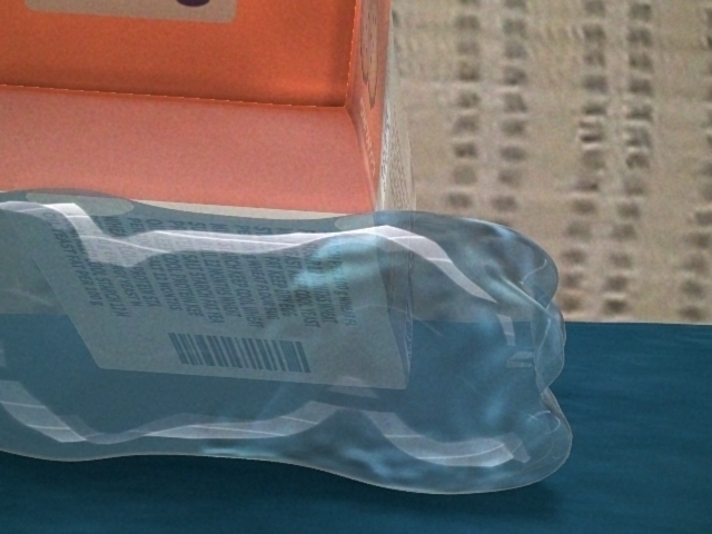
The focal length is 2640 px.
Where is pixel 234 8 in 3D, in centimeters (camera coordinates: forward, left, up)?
(53.3, 2.5, 5.2)

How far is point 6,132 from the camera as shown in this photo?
55.7cm

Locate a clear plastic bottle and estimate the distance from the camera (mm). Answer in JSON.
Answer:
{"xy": [418, 326], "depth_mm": 556}

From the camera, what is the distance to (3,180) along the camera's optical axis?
0.588 meters

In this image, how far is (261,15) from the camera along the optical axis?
532 millimetres

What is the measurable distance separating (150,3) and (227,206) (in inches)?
2.74

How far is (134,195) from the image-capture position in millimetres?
589

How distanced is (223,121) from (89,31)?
0.033 m

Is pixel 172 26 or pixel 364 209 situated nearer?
pixel 172 26

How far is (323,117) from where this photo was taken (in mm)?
529

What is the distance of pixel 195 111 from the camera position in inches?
21.03

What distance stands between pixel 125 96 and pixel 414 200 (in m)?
0.204

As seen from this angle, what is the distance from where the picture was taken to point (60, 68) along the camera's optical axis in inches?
20.92

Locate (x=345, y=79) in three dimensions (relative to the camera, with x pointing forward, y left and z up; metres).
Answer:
(0.528, 0.002, 0.038)

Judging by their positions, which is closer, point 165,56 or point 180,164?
point 165,56

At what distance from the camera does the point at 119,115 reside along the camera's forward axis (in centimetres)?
54.0

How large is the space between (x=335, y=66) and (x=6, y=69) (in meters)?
0.066
